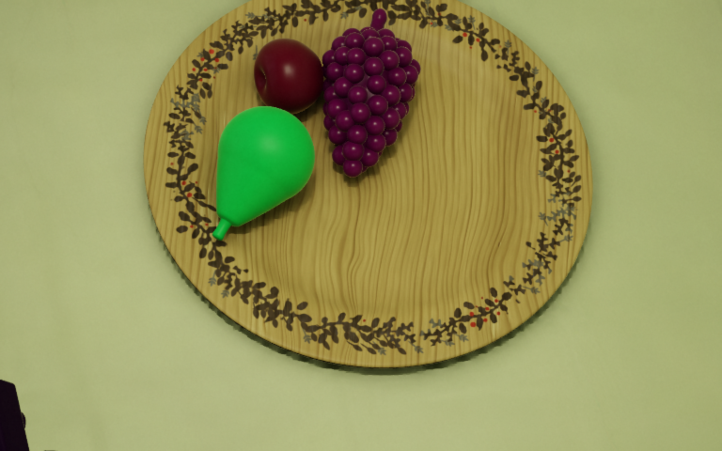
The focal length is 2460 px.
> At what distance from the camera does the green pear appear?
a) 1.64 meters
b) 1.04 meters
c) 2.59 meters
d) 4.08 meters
a)
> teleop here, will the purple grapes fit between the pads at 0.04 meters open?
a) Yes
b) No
b)
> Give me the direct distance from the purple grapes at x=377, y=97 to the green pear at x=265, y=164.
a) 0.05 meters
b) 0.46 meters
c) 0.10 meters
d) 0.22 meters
c)
